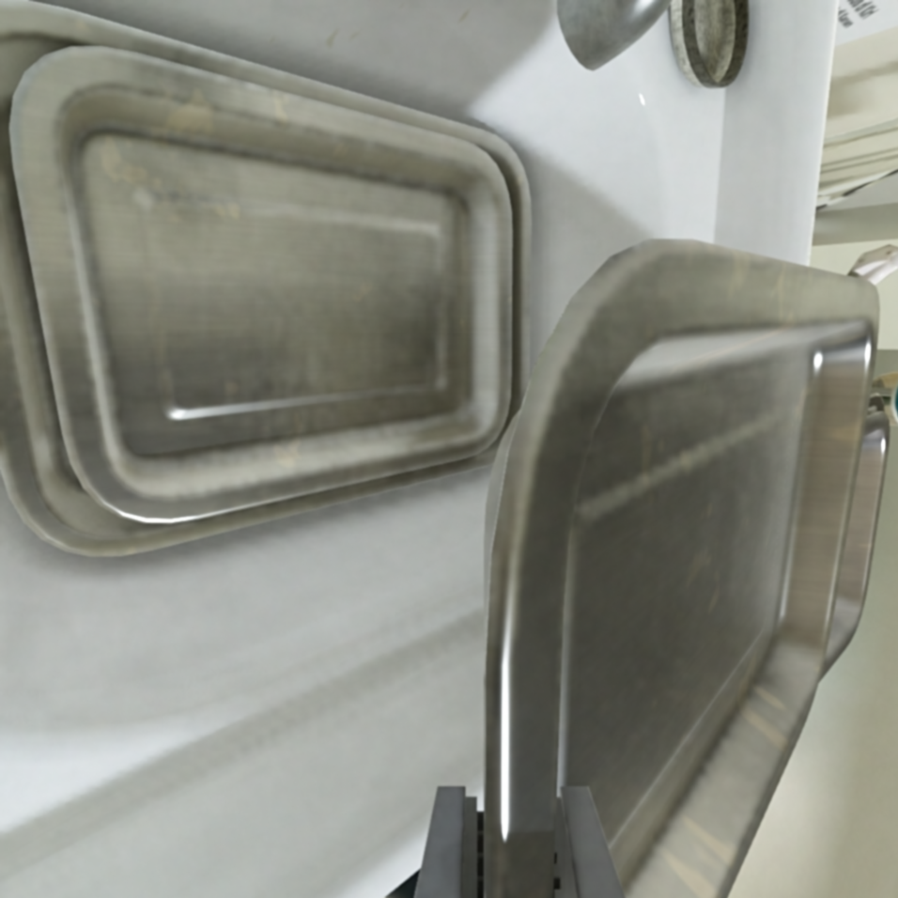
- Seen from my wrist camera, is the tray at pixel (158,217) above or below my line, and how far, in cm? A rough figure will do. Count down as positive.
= -12
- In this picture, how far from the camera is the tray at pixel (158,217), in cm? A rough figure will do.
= 27
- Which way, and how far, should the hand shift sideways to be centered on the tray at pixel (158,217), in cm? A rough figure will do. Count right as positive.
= -14
